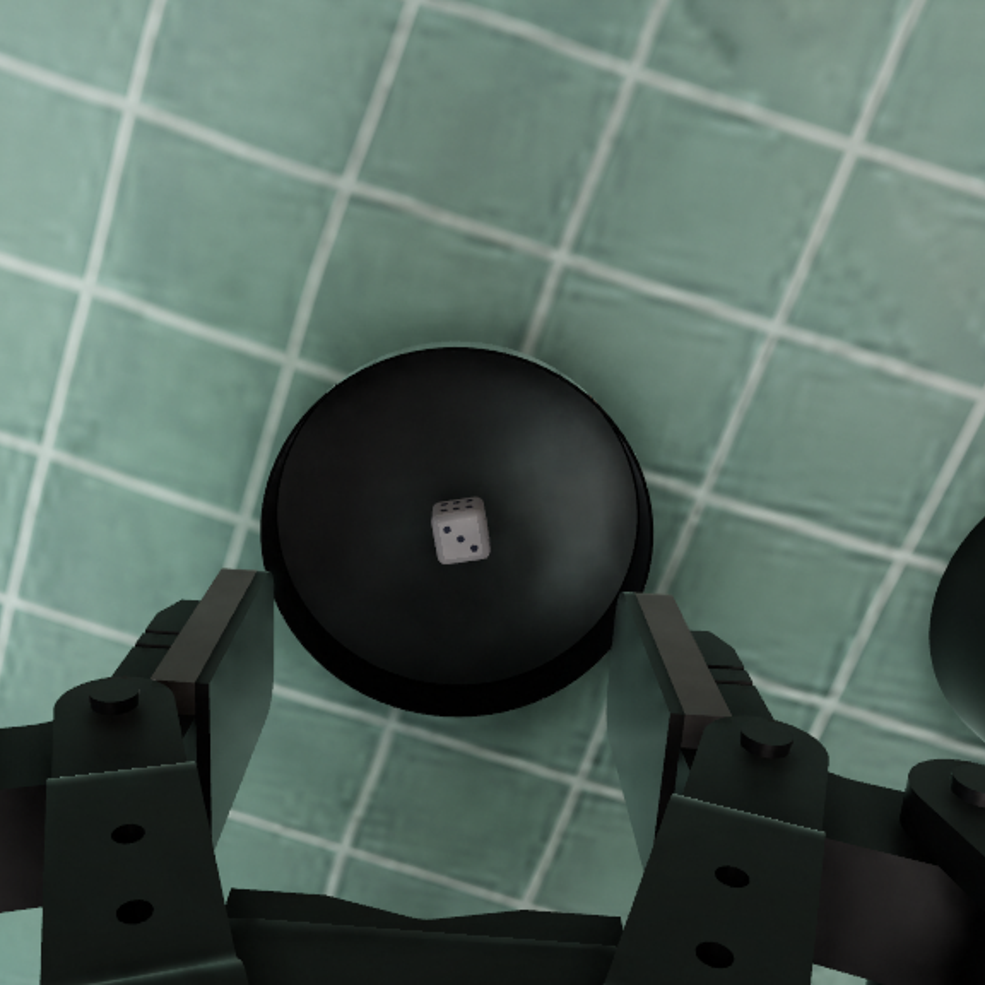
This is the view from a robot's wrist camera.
Question: From the camera's perspective on the wrist, up or down to point at the surface at (854,356)?
Answer: up

Question: What's the spacing between the jaw tips and the black round tray at (390,614)?
Answer: 0.10 meters

Question: my fingertips and the surface at (358,638), less than 0.2 meters apart? Yes or no?
Answer: yes

Question: How far left or right should I steer the arm to line up with the surface at (854,356)?
Answer: right 0.08 meters

